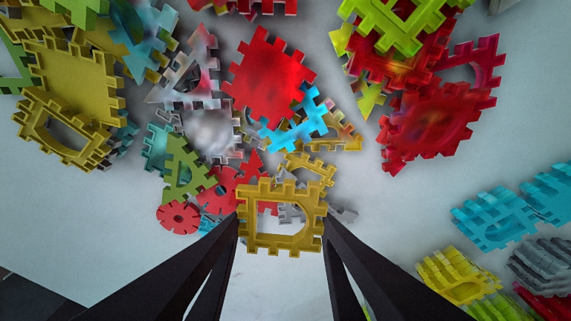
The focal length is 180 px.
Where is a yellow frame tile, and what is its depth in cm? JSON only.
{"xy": [300, 195], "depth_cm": 9.9}
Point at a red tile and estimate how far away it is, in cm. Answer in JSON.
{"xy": [264, 79], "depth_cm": 11.9}
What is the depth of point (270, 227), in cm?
19.7
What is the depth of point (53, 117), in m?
0.125
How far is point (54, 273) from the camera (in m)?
0.239
